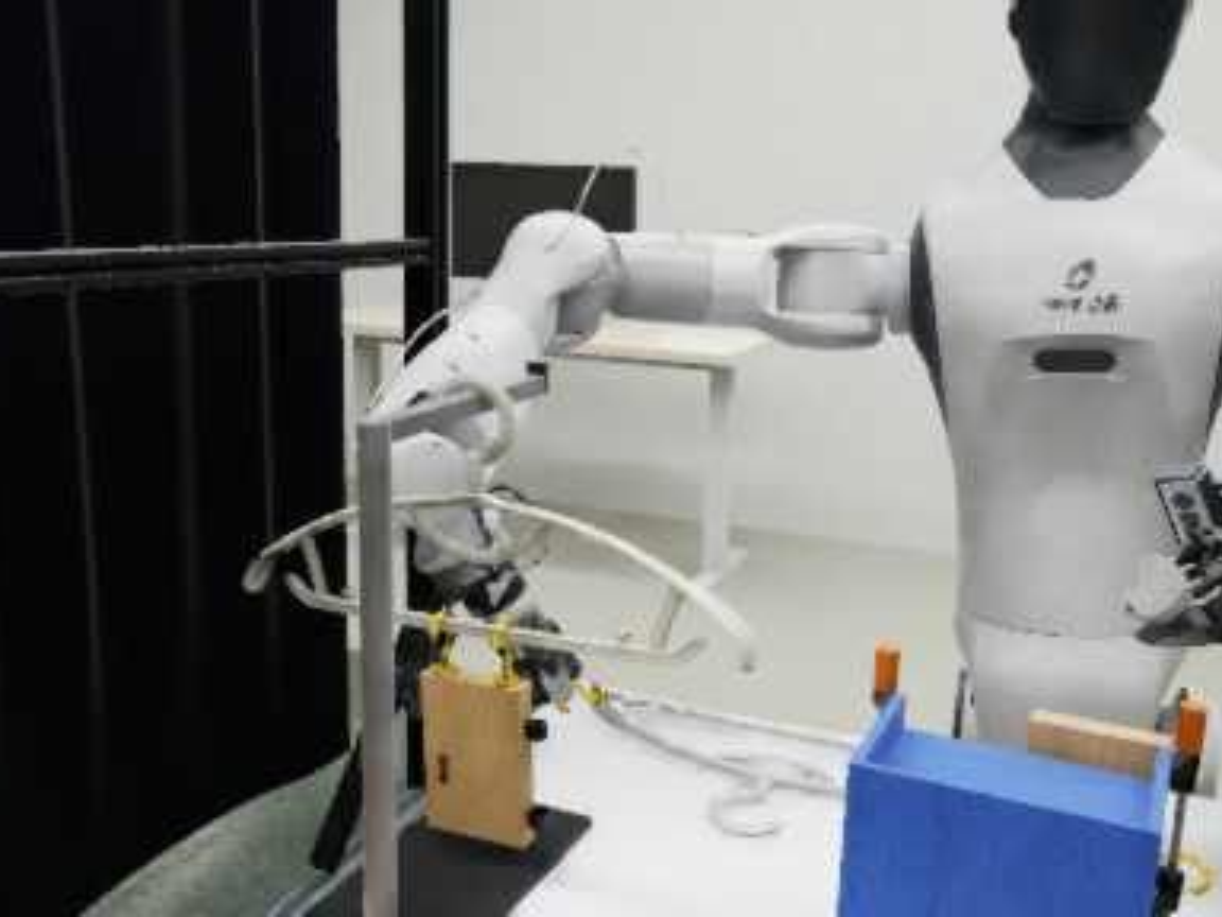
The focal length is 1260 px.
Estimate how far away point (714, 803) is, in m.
1.037
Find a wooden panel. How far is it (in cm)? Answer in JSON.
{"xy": [491, 753], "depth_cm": 91.8}
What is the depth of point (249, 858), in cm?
217.0
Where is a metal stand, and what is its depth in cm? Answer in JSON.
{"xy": [424, 864], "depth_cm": 93.2}
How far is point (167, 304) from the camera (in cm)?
194.5
